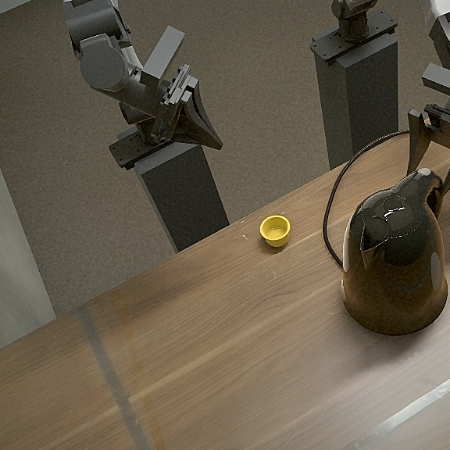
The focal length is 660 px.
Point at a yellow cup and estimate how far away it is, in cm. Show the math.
Location: (280, 224)
Edges: (275, 215), (275, 246)
Size in the image = 246 - 215 = 31 px
Real size ≈ 5.7 cm
Distance from the camera = focal length * real size / size in the image = 660 * 5.7 / 31 = 121.4 cm
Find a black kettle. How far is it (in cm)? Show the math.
Location: (404, 241)
Edges: (343, 253), (443, 249)
Size in the image = sqrt((443 - 343)^2 + (253 - 249)^2) = 100 px
Real size ≈ 14.7 cm
Distance from the camera = focal length * real size / size in the image = 660 * 14.7 / 100 = 97.0 cm
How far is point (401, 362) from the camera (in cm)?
103.7
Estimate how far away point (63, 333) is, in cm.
116.3
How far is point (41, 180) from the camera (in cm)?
263.1
